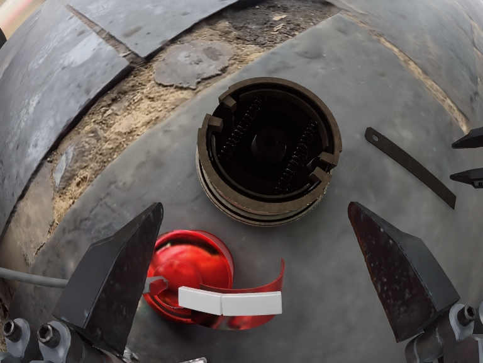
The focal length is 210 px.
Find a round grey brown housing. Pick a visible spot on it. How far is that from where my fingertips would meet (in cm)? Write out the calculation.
Where the fingertips would meet: pixel (257, 200), depth: about 9.1 cm
Round grey brown housing: pixel (283, 128), depth: about 22.6 cm
Forward = object depth - fingertip depth = 22.6 - 9.1 = 13.5 cm
Right of the fingertips: about 3.9 cm
Down from the fingertips: about -6.6 cm
Straight-line distance = sqrt(forward^2 + right^2 + down^2) = sqrt(13.5^2 + 3.9^2 + (-6.6)^2) = 15.5 cm
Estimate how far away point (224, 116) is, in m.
0.185
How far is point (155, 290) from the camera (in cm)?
12.3
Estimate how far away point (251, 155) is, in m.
0.203
